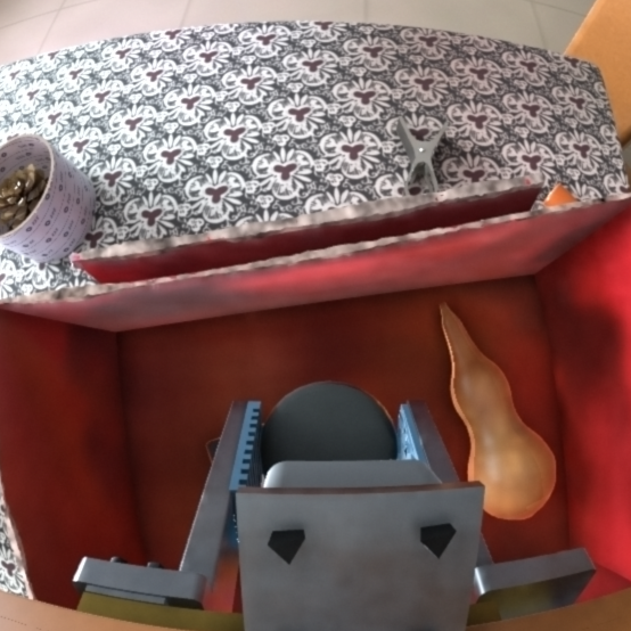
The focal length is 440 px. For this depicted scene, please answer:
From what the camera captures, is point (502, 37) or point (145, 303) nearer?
point (145, 303)

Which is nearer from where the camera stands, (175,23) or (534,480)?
(534,480)

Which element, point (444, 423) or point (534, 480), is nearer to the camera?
point (534, 480)

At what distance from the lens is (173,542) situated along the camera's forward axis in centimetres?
24.9

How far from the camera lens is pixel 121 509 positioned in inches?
9.20

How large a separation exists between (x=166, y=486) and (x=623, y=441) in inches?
10.41

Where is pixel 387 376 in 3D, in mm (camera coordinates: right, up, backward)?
(43, -36, -261)

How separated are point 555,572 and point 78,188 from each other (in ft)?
1.045

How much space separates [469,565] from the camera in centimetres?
4.3

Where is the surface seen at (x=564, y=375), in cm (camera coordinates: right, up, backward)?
(15.3, -3.6, -24.1)

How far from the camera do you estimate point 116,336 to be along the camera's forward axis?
10.73 inches

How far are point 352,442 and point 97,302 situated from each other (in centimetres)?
11.9

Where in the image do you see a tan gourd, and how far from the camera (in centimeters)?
[523, 475], 19.9 centimeters

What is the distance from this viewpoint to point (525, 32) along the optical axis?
3.770ft

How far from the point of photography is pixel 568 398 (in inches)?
9.35

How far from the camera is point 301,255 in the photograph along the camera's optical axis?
14.8cm

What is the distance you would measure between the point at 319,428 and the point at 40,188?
0.244 meters

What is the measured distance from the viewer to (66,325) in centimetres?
21.6
